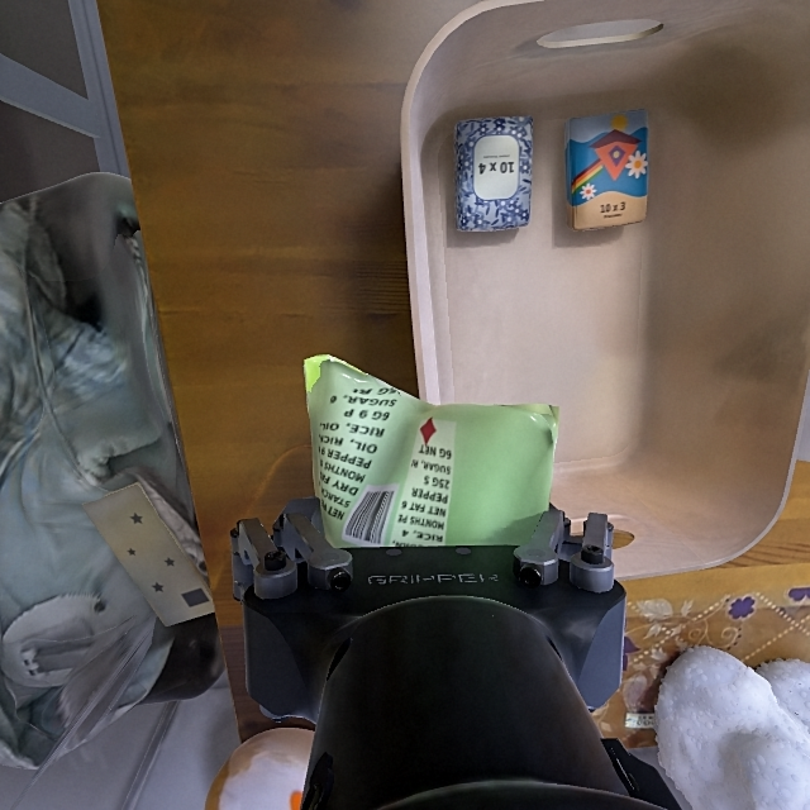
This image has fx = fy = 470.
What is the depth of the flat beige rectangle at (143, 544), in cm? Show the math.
True size ≈ 15.3 cm
Endpoints: (109, 492), (193, 618)
Size in pixels = √((193 − 109)² + (618 − 492)²) = 151 px
Depth = focal length × true size / size in pixels = 470 × 15.3 / 151 = 47.6 cm
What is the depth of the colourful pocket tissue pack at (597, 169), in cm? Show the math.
True size ≈ 5.1 cm
Endpoints: (566, 171), (647, 168)
Size in pixels = √((647 − 566)² + (171 − 168)²) = 81 px
Depth = focal length × true size / size in pixels = 470 × 5.1 / 81 = 29.6 cm
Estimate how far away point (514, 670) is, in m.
0.070
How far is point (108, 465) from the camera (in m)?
0.432
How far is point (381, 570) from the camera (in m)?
0.125
